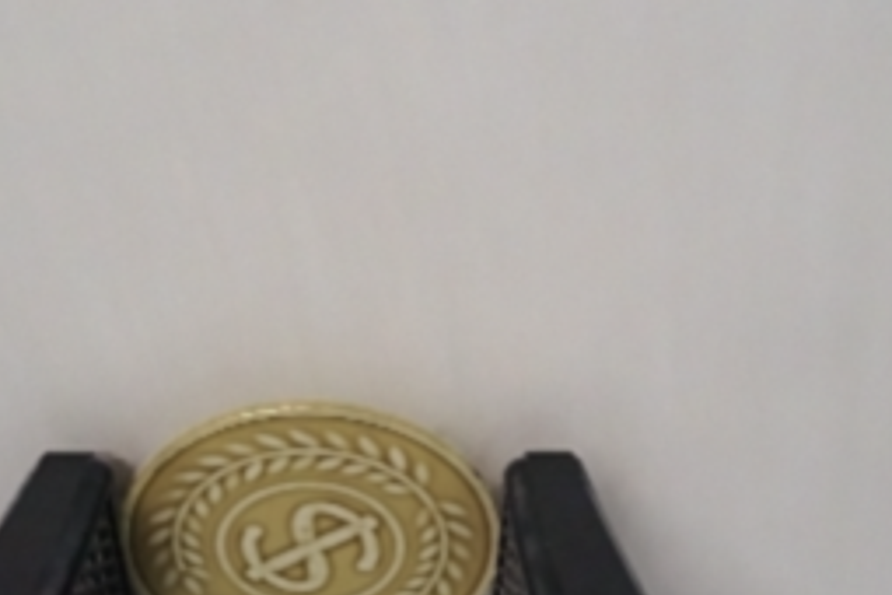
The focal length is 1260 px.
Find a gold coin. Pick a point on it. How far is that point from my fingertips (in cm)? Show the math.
Where the fingertips would meet: at (312, 541), depth ≈ 11.6 cm
Gold coin: at (306, 582), depth ≈ 11.6 cm
Forward = object depth − fingertip depth = 11.6 − 11.6 = 0.0 cm
Right of the fingertips ≈ -0.1 cm
Down from the fingertips ≈ 0.4 cm
Straight-line distance = √(forward² + right² + down²) = √(0.0² + (-0.1)² + 0.4²) = 0.4 cm
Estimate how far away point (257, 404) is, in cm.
10.4
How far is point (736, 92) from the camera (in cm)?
9.0
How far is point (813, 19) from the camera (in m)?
0.09
